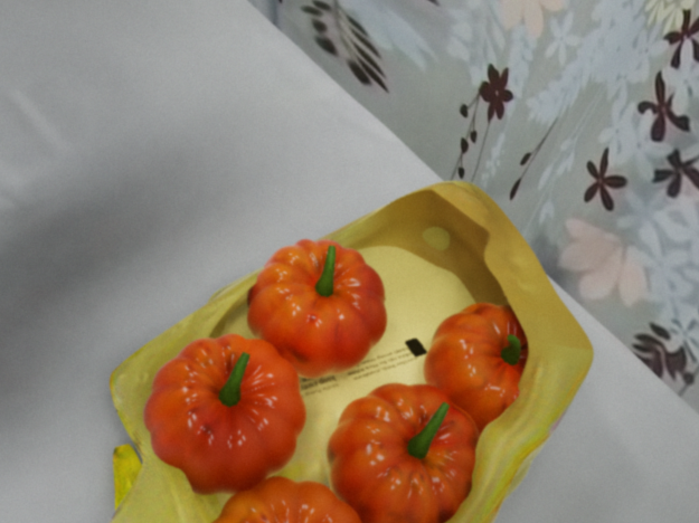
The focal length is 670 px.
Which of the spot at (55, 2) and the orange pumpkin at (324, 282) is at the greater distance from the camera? the spot at (55, 2)
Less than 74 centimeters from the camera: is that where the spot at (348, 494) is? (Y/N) Y
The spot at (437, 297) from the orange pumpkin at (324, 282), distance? 12.1 centimeters
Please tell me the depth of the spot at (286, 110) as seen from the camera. 55.9 centimeters
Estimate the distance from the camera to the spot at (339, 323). 38.3 centimeters
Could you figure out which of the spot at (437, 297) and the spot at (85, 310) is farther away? the spot at (437, 297)
